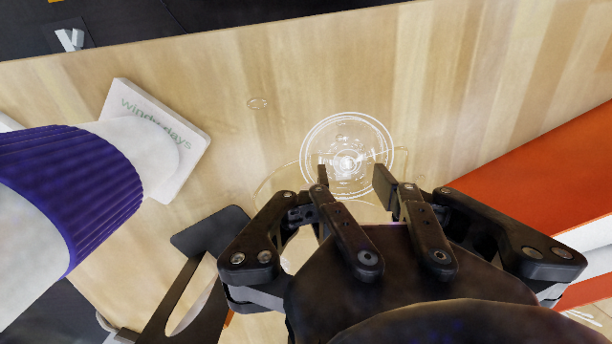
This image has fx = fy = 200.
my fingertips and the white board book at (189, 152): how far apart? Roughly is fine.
16 cm.

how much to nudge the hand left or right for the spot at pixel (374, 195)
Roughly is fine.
Right 4 cm.

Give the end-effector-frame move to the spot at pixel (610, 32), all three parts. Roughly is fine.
Right 22 cm, then up 10 cm, then forward 5 cm.

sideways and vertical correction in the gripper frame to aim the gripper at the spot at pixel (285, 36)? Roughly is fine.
Left 5 cm, then up 10 cm.

